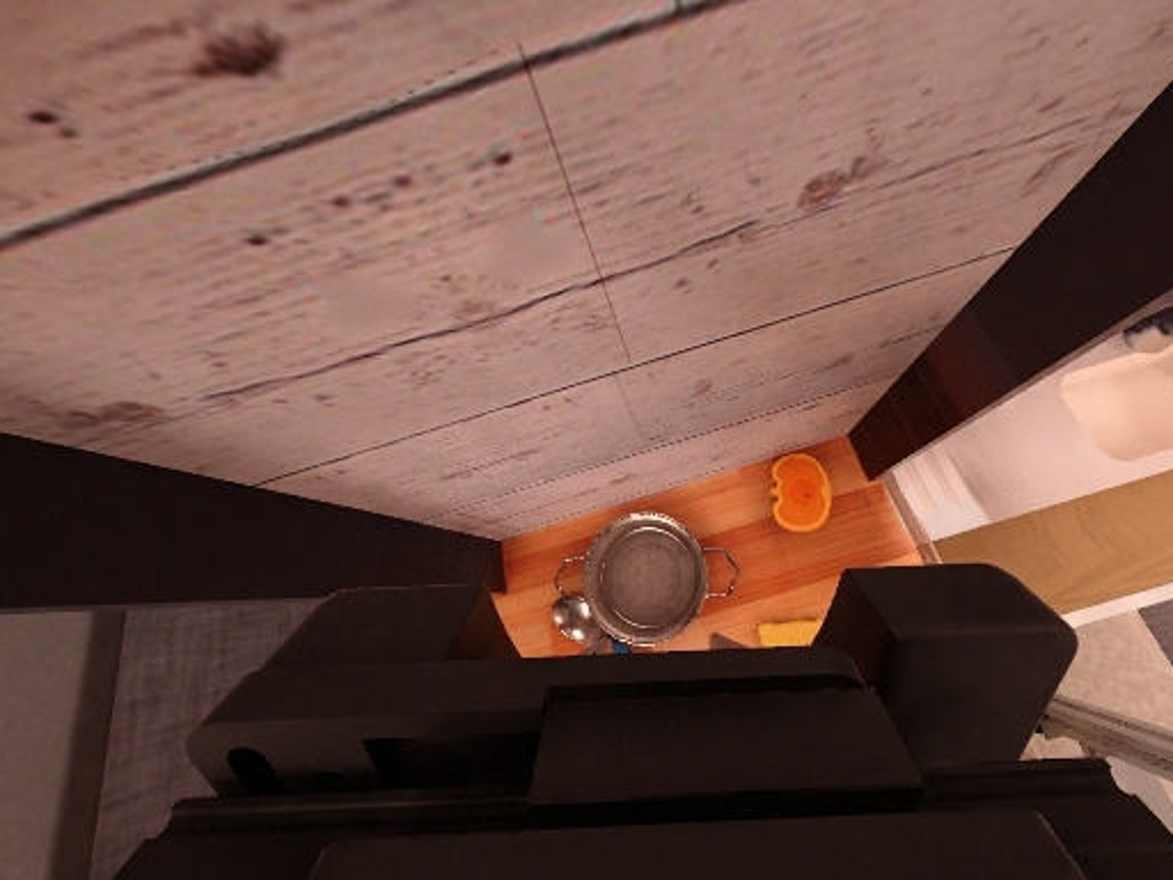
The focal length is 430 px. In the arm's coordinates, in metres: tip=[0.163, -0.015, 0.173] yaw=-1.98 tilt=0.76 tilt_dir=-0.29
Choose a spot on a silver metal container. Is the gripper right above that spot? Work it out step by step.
Silver metal container: pixel (658, 564)
Where the gripper would land: (687, 610)
Offset right in the image: about -0.023 m
Offset up in the image: about 0.037 m
Image right, in the arm's axes = (cos(yaw), sin(yaw)) = (cos(-1.98), sin(-1.98)) = (-0.398, -0.917)
Image up, in the arm's axes = (-sin(yaw), cos(yaw)) = (0.917, -0.398)
Move = offset right * image right + offset up * image up = -0.023 * (-0.398, -0.917) + 0.037 * (0.917, -0.398) = (0.043, 0.006) m
Target = tip + move = (0.163, -0.015) + (0.043, 0.006) = (0.206, -0.009) m
Length of the move = sqrt(0.043^2 + 0.006^2) = 0.043 m
Lined up (within 0.02 m)? 0.043 >= 0.02, so no
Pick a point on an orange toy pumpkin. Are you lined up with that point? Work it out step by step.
Orange toy pumpkin: pixel (803, 473)
Where the gripper would land: (687, 610)
Offset right in the image: about 0.104 m
Offset up in the image: about 0.103 m
Image right, in the arm's axes = (cos(yaw), sin(yaw)) = (cos(-1.98), sin(-1.98)) = (-0.398, -0.917)
Image up, in the arm's axes = (-sin(yaw), cos(yaw)) = (0.917, -0.398)
Move = offset right * image right + offset up * image up = 0.104 * (-0.398, -0.917) + 0.103 * (0.917, -0.398) = (0.053, -0.136) m
Target = tip + move = (0.163, -0.015) + (0.053, -0.136) = (0.216, -0.151) m
Length of the move = sqrt(0.053^2 + (-0.136)^2) = 0.146 m
Lined up (within 0.02 m)? 0.146 >= 0.02, so no
